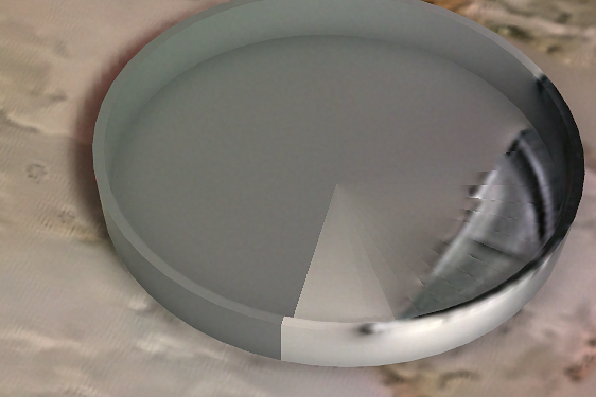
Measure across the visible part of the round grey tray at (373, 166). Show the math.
True size ≈ 17.5 cm
Edge pixels: (96, 183), (583, 183)
Size in pixels = 583 - 96 = 487 px
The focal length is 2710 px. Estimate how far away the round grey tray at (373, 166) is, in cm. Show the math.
Distance = focal length * true size / size in pixels = 2710 * 17.5 / 487 = 97.4 cm
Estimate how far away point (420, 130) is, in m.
1.004
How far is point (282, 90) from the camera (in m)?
1.016
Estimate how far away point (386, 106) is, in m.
1.012
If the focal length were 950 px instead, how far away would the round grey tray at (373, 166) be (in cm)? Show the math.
Distance = focal length * true size / size in pixels = 950 * 17.5 / 487 = 34.1 cm
